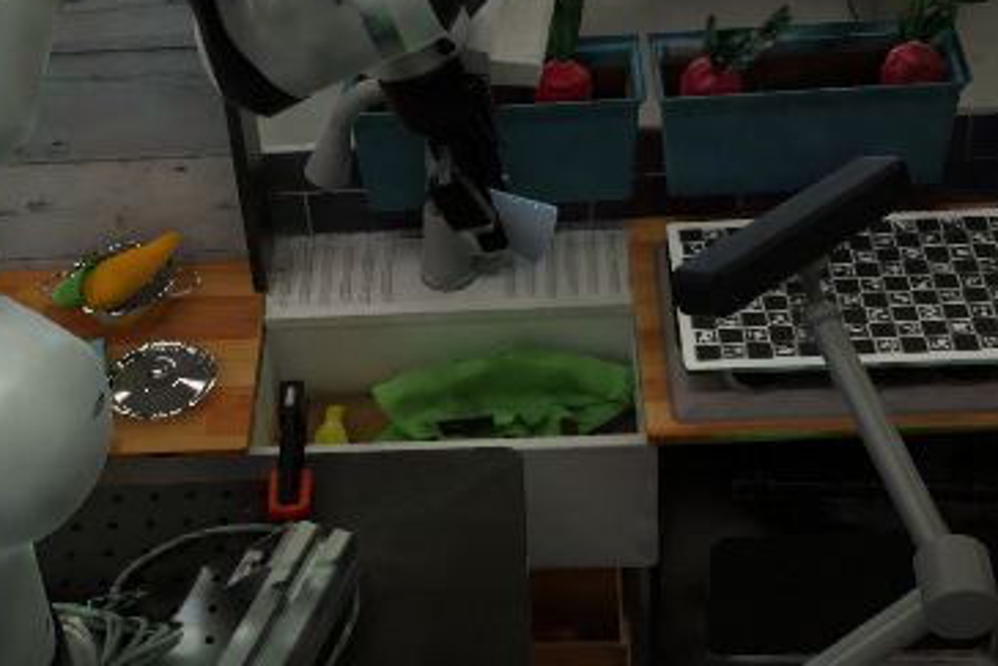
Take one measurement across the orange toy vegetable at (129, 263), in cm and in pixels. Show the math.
Actual span ≈ 10.9 cm
Edges: (76, 303), (170, 233)
Span in pixels = √((170 - 76)² + (303 - 233)²) = 117 px
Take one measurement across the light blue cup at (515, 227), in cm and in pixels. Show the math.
Actual span ≈ 4.4 cm
Edges: (509, 251), (524, 197)
Span in pixels = √((524 - 509)² + (251 - 197)²) = 56 px
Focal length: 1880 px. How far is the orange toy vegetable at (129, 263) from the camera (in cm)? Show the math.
Distance from the camera = focal length · actual span / span in pixels = 1880 · 10.9 / 117 = 175.1 cm
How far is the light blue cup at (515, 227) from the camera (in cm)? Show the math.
Distance from the camera = focal length · actual span / span in pixels = 1880 · 4.4 / 56 = 147.7 cm
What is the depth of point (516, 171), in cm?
164.2
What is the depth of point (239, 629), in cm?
114.4
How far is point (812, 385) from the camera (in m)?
1.504
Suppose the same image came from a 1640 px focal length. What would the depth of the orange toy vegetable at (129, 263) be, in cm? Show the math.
Distance from the camera = focal length · actual span / span in pixels = 1640 · 10.9 / 117 = 152.8 cm
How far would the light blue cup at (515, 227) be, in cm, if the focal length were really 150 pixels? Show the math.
Distance from the camera = focal length · actual span / span in pixels = 150 · 4.4 / 56 = 11.8 cm
